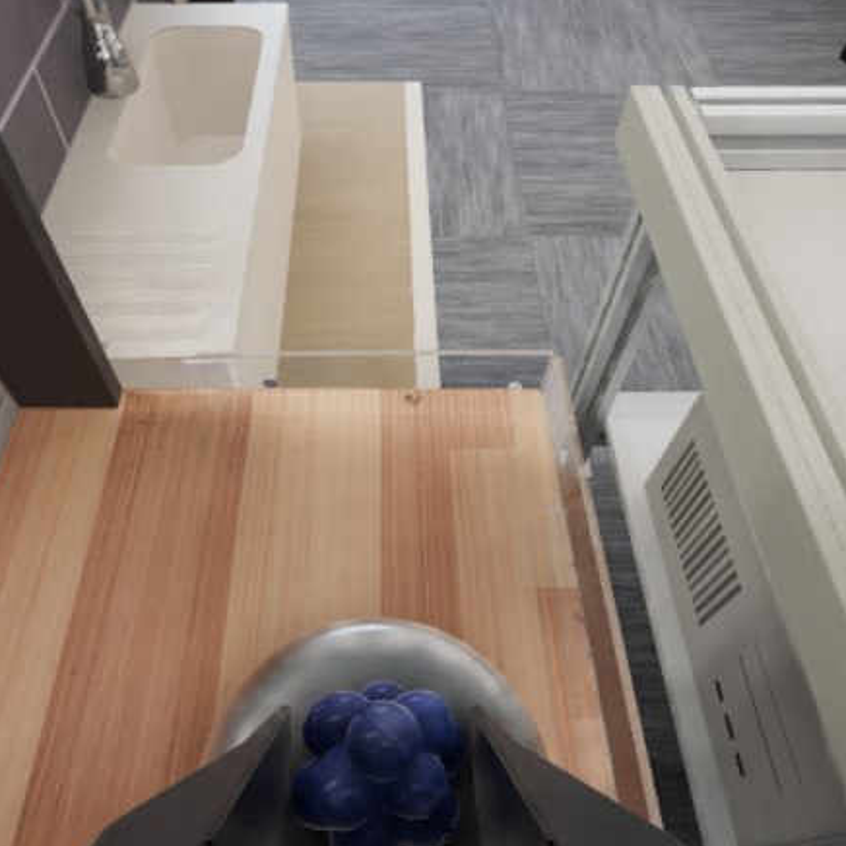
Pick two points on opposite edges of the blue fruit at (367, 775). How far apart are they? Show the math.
True size ~ 3.8 cm
Edge pixels: (299, 769), (448, 783)
Size in the image = sqrt((448 - 299)**2 + (783 - 769)**2) = 150 px
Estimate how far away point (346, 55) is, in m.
1.531
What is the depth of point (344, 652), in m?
0.195
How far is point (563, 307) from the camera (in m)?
1.098
